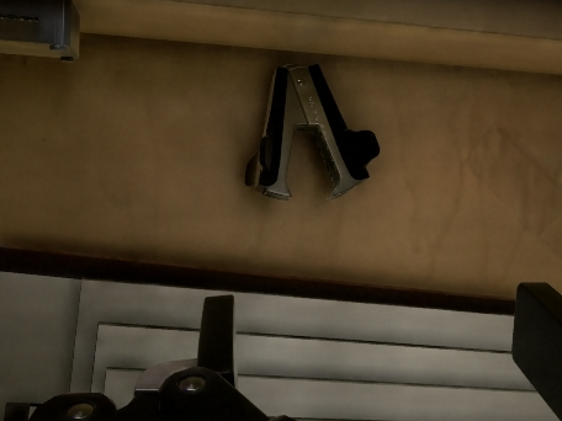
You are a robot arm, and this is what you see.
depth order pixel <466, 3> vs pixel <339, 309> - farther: Pixel <339, 309>
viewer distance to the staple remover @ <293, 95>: 266mm
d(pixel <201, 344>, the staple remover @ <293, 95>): 152mm
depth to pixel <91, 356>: 261mm
